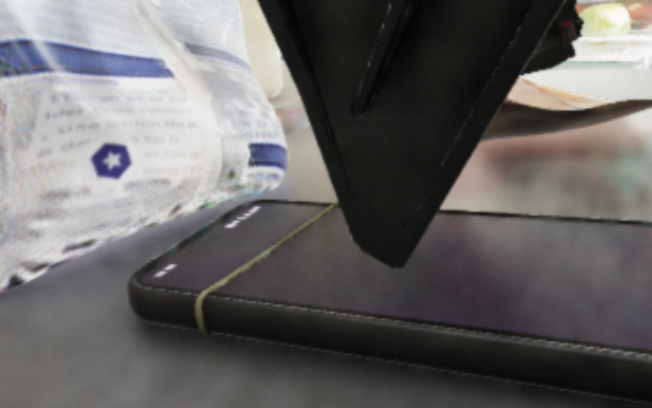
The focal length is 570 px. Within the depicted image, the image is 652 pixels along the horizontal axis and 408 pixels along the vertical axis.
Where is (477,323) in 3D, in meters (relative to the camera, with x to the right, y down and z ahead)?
(0.033, 0.026, 0.128)

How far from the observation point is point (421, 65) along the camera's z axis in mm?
108

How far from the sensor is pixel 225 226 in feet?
0.65

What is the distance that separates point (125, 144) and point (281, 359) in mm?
98

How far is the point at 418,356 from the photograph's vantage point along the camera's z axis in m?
0.13

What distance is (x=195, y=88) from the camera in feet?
0.73

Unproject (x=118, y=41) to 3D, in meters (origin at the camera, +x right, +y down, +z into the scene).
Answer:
(-0.080, -0.063, 0.215)

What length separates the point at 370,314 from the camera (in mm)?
135

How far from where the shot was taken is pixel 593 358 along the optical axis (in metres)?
0.11

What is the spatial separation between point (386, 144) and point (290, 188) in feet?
0.53

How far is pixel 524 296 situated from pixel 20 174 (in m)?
0.16

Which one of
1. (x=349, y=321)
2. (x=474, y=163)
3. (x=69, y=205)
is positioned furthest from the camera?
(x=474, y=163)

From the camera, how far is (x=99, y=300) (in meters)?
0.17

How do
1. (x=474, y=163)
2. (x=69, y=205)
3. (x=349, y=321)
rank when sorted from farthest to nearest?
(x=474, y=163) → (x=69, y=205) → (x=349, y=321)

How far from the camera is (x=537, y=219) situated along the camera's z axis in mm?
185

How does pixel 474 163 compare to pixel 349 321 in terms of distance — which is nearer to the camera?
pixel 349 321

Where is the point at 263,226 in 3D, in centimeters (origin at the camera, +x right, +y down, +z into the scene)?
(-2.1, 0.8, 19.5)

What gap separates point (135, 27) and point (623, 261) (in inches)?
7.67

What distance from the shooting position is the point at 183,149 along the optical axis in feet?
0.69

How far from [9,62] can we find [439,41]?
0.486 feet

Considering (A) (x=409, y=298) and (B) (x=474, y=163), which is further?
(B) (x=474, y=163)

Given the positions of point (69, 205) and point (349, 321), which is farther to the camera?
point (69, 205)

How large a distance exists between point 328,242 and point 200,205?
0.255ft
